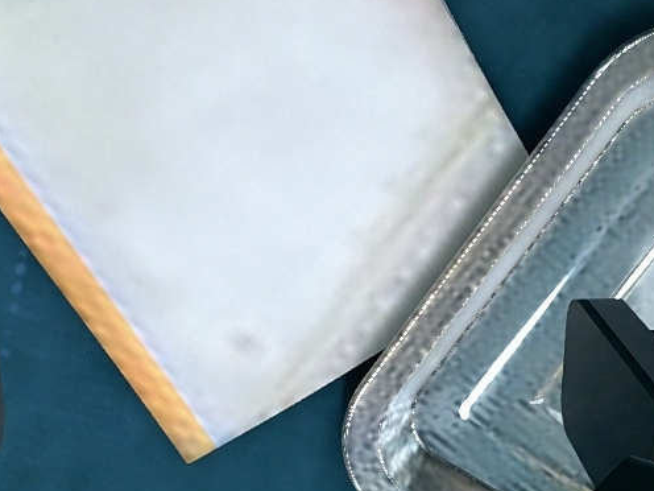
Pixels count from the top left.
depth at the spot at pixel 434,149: 302 millimeters
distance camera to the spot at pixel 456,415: 331 millimeters
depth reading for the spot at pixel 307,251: 310 millimeters
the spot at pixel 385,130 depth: 299 millimeters
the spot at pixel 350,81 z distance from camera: 293 millimeters
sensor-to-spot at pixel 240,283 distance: 313 millimeters
